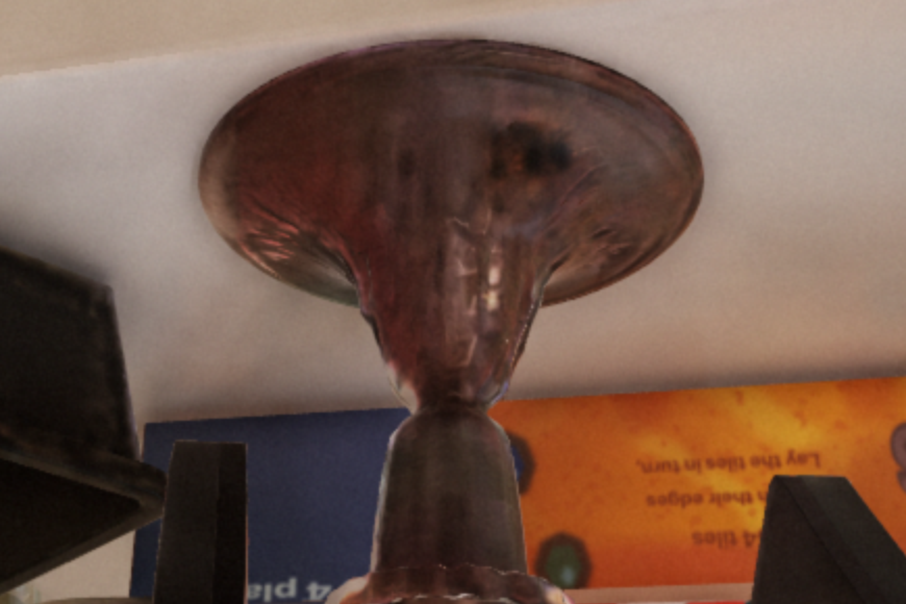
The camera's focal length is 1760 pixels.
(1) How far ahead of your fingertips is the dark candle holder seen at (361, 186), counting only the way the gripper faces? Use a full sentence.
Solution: Along where the gripper points, the separation between its tips and the dark candle holder seen at (361, 186) is 5.9in.
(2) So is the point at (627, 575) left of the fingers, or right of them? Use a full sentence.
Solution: Compared with the jaws, the point at (627, 575) is off to the right.
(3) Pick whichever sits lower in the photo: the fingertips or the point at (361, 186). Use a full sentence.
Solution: The fingertips are lower in the photo.
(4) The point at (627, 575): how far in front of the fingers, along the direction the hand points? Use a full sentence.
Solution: To be level with the point at (627, 575), the gripper must still advance 7.5in.
